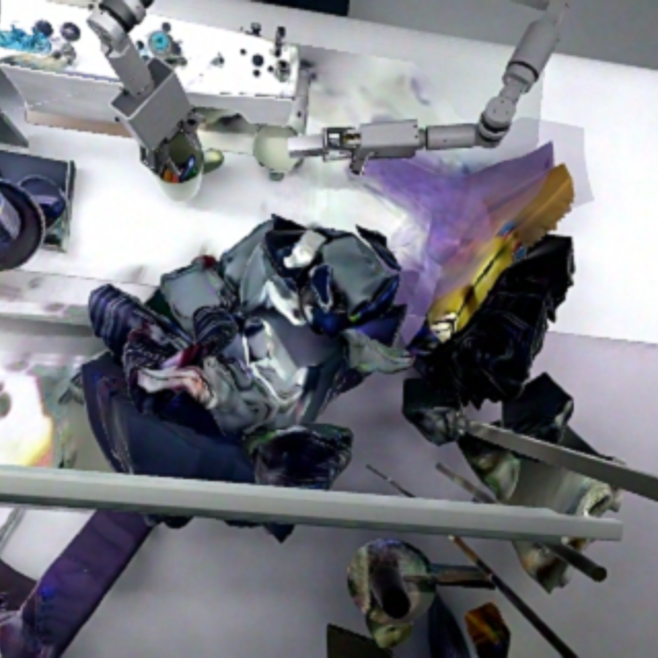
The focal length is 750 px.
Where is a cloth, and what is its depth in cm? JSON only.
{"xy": [529, 218], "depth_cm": 135.2}
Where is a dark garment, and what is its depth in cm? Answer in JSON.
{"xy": [192, 410], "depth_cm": 117.3}
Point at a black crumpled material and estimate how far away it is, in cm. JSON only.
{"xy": [545, 274], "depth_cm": 129.1}
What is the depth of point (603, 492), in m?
1.285
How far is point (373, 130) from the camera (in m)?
1.215
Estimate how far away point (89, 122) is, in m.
1.405
